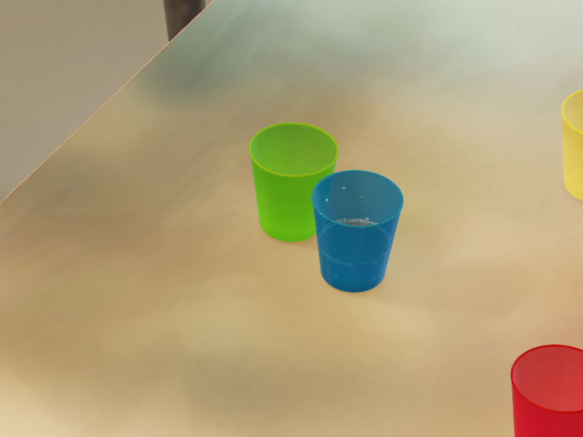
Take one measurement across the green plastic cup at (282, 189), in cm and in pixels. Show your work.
Physical span ≈ 10.0 cm
Edges: (271, 236), (300, 122)
Span in pixels = √((300 - 271)² + (236 - 122)²) = 118 px
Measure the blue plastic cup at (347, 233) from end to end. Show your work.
Physical span ≈ 10.0 cm
Edges: (334, 288), (364, 170)
Span in pixels = √((364 - 334)² + (288 - 170)²) = 122 px
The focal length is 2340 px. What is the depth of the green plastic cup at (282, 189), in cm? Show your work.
Depth = focal length × physical span / span in pixels = 2340 × 10.0 / 118 = 198.3 cm
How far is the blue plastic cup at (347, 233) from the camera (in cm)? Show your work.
Depth = focal length × physical span / span in pixels = 2340 × 10.0 / 122 = 191.8 cm
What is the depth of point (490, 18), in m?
2.267
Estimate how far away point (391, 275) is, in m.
1.961
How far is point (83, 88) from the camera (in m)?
3.400
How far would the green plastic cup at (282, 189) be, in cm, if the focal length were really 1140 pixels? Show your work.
Depth = focal length × physical span / span in pixels = 1140 × 10.0 / 118 = 96.6 cm
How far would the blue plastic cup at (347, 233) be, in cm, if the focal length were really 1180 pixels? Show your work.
Depth = focal length × physical span / span in pixels = 1180 × 10.0 / 122 = 96.7 cm
